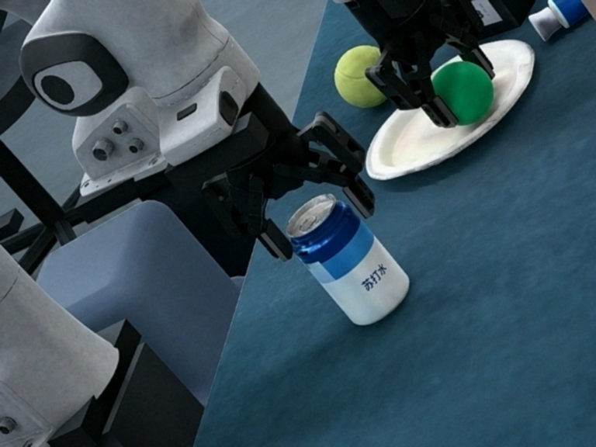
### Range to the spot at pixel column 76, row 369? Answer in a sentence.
The spot at pixel column 76, row 369 lies at roughly 2.15 metres from the camera.

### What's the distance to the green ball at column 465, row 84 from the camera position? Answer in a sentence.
Judging by eye, the green ball at column 465, row 84 is 2.08 metres from the camera.

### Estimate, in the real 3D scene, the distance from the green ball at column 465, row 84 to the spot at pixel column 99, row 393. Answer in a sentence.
Going straight from the green ball at column 465, row 84 to the spot at pixel column 99, row 393 covers 0.48 metres.

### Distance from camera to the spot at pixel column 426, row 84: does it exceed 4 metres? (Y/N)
N

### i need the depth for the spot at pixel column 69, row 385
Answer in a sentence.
The spot at pixel column 69, row 385 appears at a camera distance of 2.14 metres.

